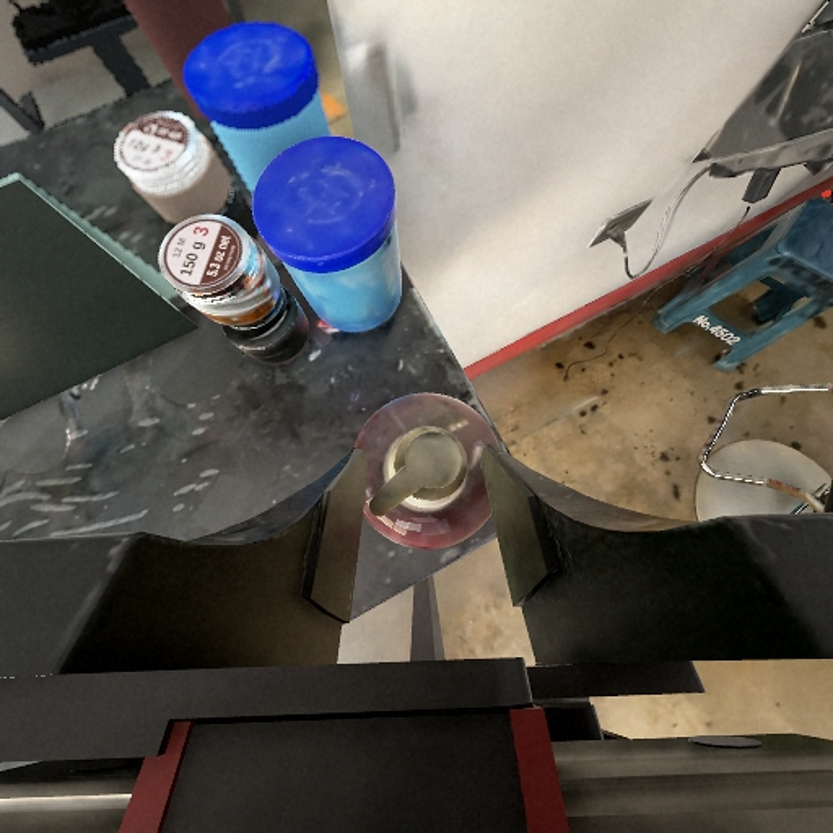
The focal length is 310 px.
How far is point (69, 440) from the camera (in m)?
0.34
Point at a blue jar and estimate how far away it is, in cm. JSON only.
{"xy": [381, 283], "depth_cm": 28.8}
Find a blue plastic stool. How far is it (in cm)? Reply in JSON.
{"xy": [809, 261], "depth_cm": 99.9}
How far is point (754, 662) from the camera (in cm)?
115.2
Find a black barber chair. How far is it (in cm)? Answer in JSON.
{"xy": [811, 497], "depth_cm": 82.0}
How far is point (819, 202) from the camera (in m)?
1.05
